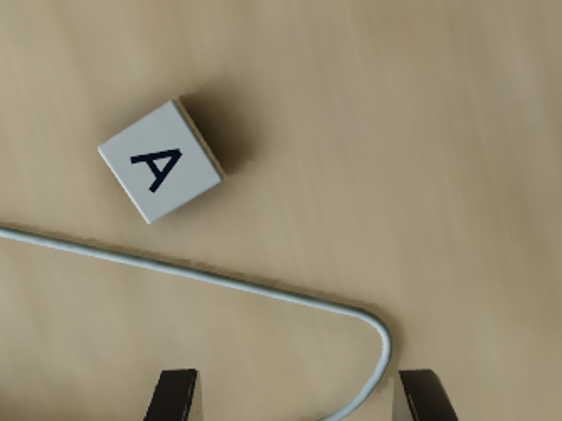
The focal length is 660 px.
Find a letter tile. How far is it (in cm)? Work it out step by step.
Pixel: (153, 157)
Edges: (136, 121), (186, 201)
Size in pixels = sqrt((186 - 136)**2 + (201 - 121)**2) = 94 px
Real size ~ 1.9 cm
Depth = focal length * real size / size in pixels = 660 * 1.9 / 94 = 13.3 cm
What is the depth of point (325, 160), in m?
0.14
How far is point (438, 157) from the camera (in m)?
0.14
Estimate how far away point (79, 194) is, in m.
0.14
